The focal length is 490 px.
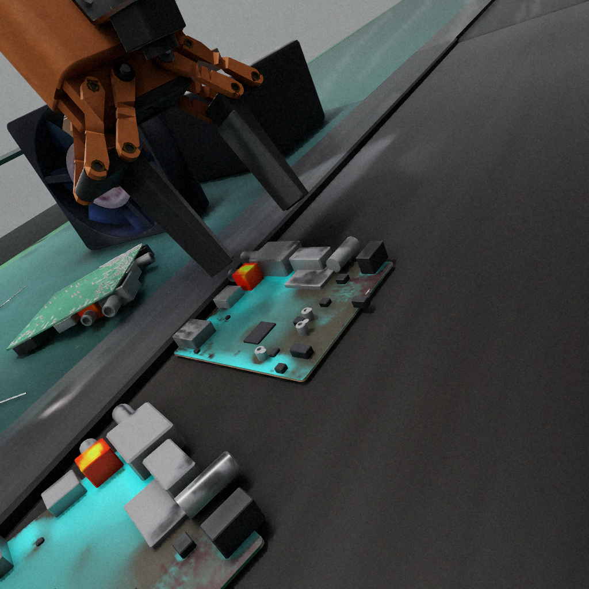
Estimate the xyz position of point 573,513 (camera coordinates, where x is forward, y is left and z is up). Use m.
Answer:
(0.125, -0.071, -0.056)

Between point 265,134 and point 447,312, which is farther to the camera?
point 265,134

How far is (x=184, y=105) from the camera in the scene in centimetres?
29.1

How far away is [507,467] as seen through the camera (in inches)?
5.62

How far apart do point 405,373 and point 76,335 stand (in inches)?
9.24

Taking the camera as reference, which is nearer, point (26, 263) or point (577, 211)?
point (577, 211)

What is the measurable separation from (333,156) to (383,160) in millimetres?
55

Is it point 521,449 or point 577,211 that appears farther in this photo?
point 577,211

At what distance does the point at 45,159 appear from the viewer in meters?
0.454

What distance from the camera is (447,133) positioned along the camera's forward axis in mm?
398

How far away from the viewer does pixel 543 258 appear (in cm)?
21.6

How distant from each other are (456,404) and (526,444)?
1.05 inches

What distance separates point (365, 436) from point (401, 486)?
0.081 ft

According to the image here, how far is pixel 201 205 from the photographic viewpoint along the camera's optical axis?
461mm

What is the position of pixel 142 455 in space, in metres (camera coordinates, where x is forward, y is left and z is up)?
(0.189, 0.058, -0.062)

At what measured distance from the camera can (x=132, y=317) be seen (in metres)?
0.319

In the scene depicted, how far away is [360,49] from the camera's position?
3.236 feet
